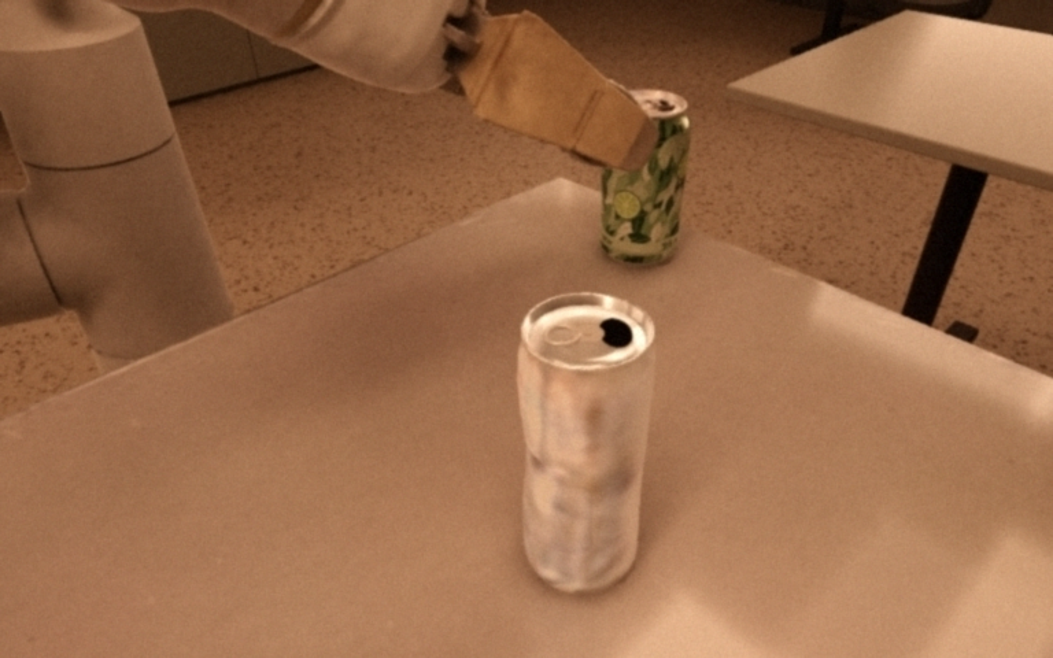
The breadth of the silver drink can @ (573, 437) is about 4.9 centimetres.
From the look of it, the silver drink can @ (573, 437) is 29.1 centimetres from the camera.
